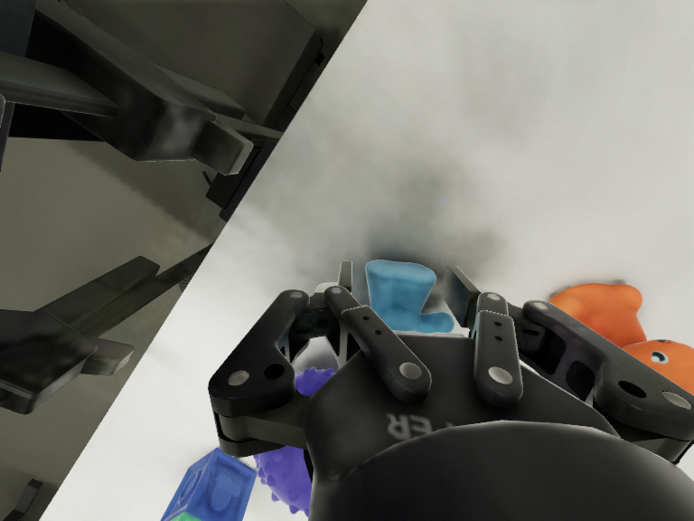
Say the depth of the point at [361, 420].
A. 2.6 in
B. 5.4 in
A

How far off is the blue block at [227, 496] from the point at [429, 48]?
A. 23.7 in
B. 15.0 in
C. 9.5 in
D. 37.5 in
B

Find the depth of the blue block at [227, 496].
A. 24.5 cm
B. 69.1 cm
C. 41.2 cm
A

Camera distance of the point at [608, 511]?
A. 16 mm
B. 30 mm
B

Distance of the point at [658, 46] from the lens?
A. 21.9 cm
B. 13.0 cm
B

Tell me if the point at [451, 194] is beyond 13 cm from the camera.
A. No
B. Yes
B

